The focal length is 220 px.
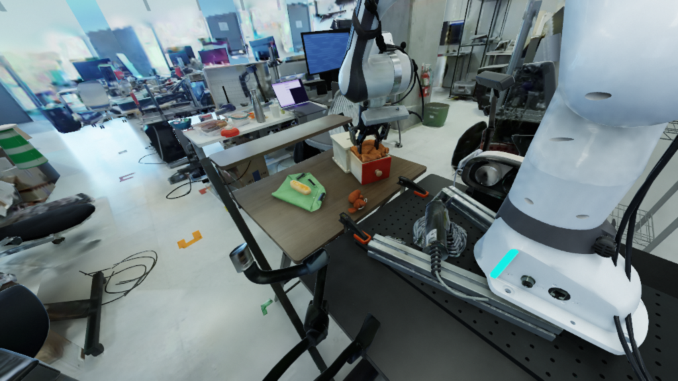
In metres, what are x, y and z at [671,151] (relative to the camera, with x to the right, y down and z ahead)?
(0.349, -0.041, 0.233)

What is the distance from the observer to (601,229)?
11.57 inches

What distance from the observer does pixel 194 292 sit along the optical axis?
128.1 cm

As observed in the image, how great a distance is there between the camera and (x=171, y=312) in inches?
46.88

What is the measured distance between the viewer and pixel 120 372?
3.222ft

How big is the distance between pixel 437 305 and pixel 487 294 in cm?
8.9

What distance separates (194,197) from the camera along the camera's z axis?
2079mm

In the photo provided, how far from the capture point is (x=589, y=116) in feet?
0.653

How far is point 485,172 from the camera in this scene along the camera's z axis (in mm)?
565

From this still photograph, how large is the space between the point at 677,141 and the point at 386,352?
17.33 inches

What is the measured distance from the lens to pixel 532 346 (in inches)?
13.92

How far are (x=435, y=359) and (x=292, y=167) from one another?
2.595 feet

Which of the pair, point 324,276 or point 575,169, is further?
point 324,276

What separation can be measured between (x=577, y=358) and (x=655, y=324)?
0.552 feet

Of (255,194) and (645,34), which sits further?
(255,194)

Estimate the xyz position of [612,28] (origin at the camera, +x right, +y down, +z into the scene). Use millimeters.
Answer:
(210, -125, 170)

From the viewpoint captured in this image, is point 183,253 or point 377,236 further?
point 183,253
